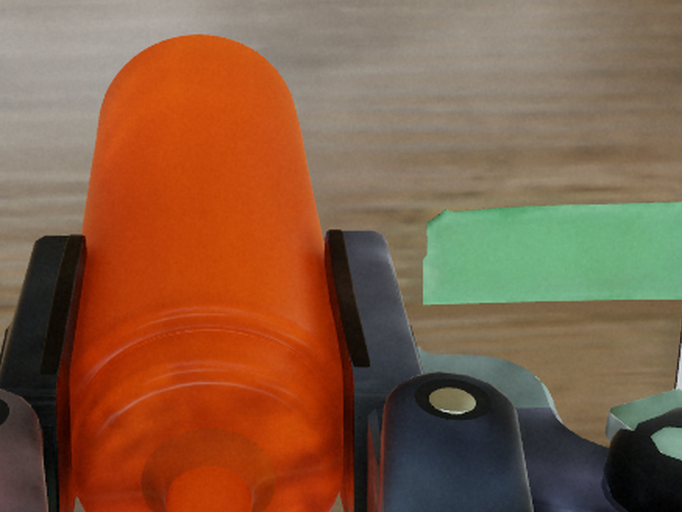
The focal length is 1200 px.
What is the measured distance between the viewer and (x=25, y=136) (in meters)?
0.246

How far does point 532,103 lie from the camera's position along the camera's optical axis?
0.257 meters

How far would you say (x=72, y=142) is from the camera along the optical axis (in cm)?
24.8

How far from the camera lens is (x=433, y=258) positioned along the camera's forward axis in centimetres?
27.0

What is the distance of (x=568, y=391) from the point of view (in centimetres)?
28.9

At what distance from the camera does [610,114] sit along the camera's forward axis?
26.0 centimetres

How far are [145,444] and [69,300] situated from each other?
1.8cm

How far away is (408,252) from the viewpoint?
0.881 feet

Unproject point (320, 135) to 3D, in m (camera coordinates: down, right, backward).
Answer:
(-0.026, -0.004, -0.254)

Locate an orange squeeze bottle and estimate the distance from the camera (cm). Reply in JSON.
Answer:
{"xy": [230, 448], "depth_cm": 12.6}

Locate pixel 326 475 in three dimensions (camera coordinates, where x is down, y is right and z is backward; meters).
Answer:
(0.023, -0.002, -0.130)

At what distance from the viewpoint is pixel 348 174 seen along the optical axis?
0.259 metres
